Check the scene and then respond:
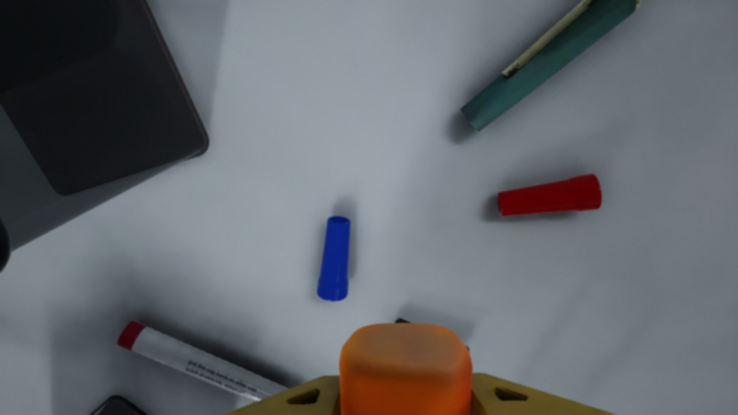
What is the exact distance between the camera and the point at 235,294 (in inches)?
7.58

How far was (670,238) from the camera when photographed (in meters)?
0.163

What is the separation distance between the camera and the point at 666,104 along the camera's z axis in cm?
14.5

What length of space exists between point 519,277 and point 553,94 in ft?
0.253

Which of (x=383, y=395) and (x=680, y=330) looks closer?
(x=383, y=395)

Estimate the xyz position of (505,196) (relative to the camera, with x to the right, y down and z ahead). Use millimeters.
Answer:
(53, -4, 155)

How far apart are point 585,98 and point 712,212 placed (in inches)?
2.77

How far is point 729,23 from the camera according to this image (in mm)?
134

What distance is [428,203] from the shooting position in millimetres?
167

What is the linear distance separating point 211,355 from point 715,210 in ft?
0.760

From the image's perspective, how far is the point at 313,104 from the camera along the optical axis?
0.513ft

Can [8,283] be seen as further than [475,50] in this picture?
Yes

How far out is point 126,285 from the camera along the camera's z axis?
197 millimetres

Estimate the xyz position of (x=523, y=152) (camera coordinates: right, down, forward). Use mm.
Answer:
(60, -21, 156)

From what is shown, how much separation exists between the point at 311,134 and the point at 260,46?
3.7cm

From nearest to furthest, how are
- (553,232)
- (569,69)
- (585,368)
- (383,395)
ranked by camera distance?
(383,395), (569,69), (553,232), (585,368)

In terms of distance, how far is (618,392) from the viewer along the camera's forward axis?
0.193 metres
